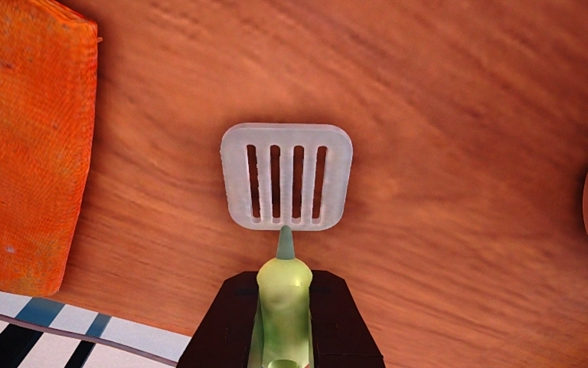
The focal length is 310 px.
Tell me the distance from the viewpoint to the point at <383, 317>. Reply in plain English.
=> The distance between the lens and the point at <383, 317> is 13.5 cm.
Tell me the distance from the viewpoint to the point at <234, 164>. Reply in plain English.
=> The distance between the lens and the point at <234, 164> is 8.0 cm.
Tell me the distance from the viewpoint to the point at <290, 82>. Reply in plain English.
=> The distance between the lens and the point at <290, 82> is 8.6 cm.
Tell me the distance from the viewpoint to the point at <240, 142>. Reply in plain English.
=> The distance between the lens and the point at <240, 142> is 7.6 cm.
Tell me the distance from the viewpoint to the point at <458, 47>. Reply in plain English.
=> The distance between the lens and the point at <458, 47> is 8.1 cm.
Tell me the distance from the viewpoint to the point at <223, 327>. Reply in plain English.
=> The distance between the lens and the point at <223, 327> is 7.8 cm.
